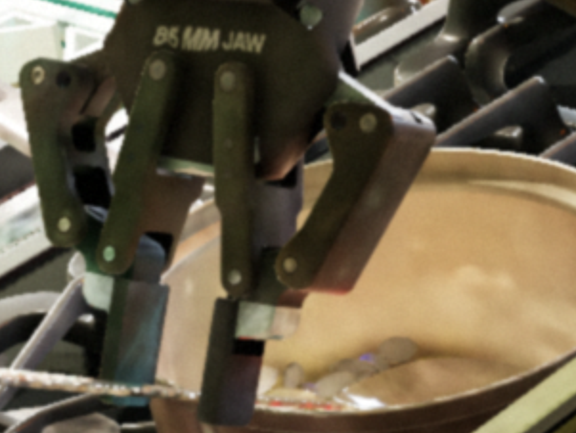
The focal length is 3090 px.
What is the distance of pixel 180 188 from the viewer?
3.077ft

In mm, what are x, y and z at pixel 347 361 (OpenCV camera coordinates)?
(21, 52, 1109)

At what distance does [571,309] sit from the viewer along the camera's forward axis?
1.077m

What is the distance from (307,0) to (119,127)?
751 millimetres

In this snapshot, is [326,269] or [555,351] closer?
[326,269]

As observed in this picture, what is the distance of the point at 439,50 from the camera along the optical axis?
57.51 inches

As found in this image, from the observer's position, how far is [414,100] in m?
1.368

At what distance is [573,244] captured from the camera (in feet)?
3.494

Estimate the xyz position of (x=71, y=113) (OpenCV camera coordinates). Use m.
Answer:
(-0.066, -0.031, 0.945)

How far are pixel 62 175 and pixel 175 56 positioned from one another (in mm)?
54

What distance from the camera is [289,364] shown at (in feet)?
3.619

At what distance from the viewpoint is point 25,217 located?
1.578 metres

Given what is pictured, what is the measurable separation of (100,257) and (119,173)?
0.027 metres

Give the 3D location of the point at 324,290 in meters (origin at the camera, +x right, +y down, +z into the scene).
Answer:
(0.011, 0.022, 0.901)

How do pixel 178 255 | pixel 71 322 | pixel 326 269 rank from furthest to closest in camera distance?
pixel 71 322
pixel 178 255
pixel 326 269

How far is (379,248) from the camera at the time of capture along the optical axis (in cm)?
110.2

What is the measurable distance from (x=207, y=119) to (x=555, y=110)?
462 mm

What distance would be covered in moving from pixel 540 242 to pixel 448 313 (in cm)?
5.0

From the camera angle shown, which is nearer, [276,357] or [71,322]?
[276,357]

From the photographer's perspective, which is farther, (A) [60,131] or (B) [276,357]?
(B) [276,357]

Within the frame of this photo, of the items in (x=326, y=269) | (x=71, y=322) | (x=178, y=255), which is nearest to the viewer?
(x=326, y=269)

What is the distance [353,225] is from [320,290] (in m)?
0.023

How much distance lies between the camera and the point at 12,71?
5.908 feet
